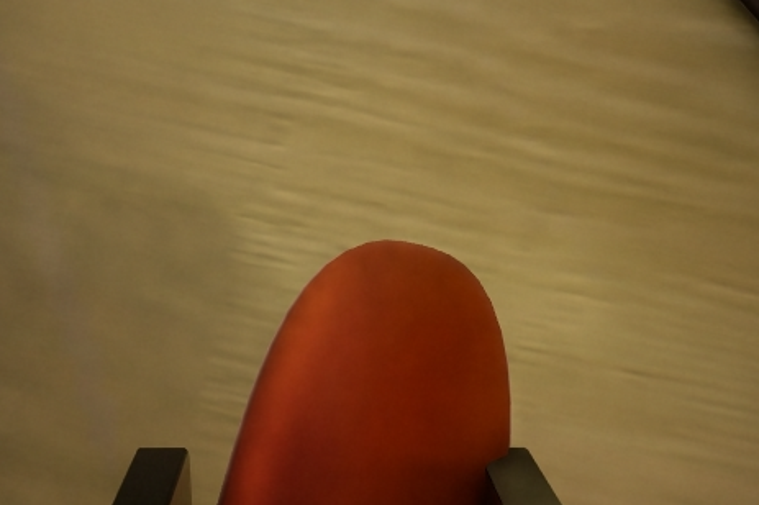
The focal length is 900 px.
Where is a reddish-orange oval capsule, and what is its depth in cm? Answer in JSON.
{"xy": [354, 386], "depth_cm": 12.1}
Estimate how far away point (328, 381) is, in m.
0.122
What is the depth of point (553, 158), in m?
0.232
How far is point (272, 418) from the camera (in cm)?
12.1
